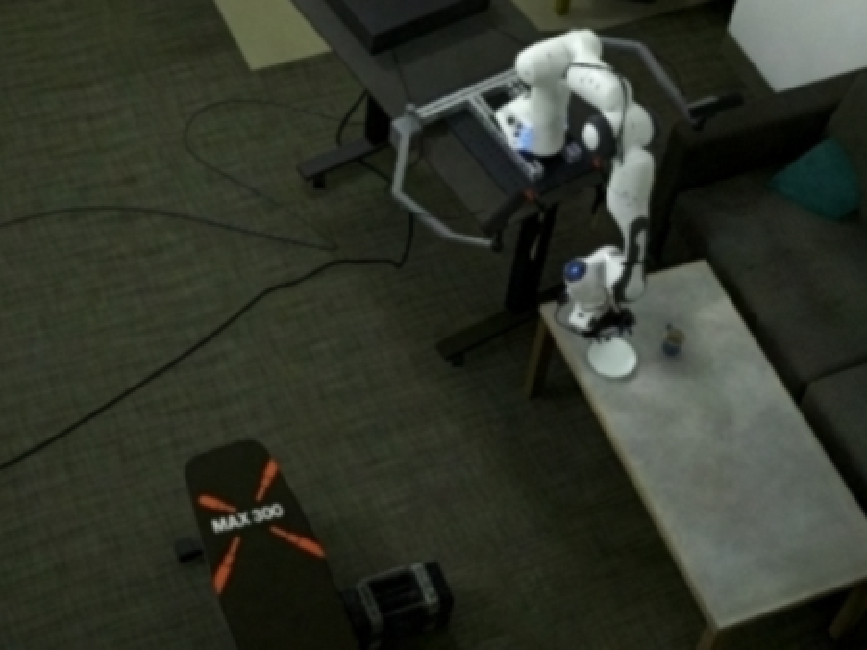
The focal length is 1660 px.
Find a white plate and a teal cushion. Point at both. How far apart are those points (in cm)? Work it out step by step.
White plate: pixel (612, 364), depth ≈ 479.7 cm
Teal cushion: pixel (837, 179), depth ≈ 521.8 cm
Difference across the image ≈ 93.3 cm
Depth difference = 521.8 - 479.7 = 42.1 cm
Total distance = sqrt(difference across the image^2 + depth difference^2) = sqrt(93.3^2 + 42.1^2) = 102.4 cm
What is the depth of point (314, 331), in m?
5.32
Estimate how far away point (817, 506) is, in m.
4.58
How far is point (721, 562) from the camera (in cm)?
443.7
